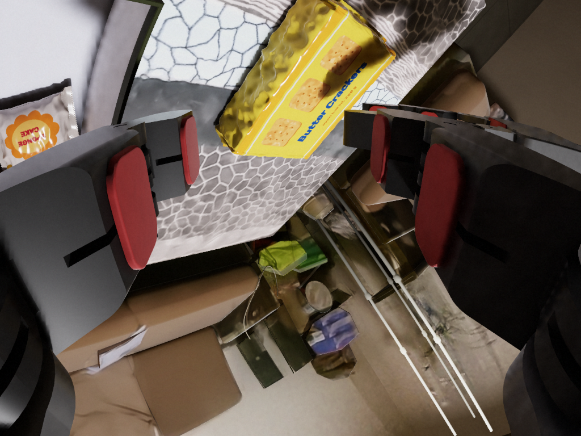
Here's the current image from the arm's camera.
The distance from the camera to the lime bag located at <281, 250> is 62.4 inches.
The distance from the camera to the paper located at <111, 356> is 37.4 inches.
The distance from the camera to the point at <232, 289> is 48.3 inches.
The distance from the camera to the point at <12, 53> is 5.0 inches.
